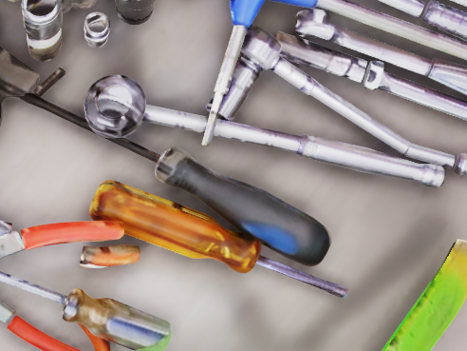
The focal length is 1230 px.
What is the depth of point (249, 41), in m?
0.84
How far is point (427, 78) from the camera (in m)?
0.88
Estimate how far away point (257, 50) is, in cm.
83.4
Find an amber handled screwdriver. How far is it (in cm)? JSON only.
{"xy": [233, 251], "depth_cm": 80.2}
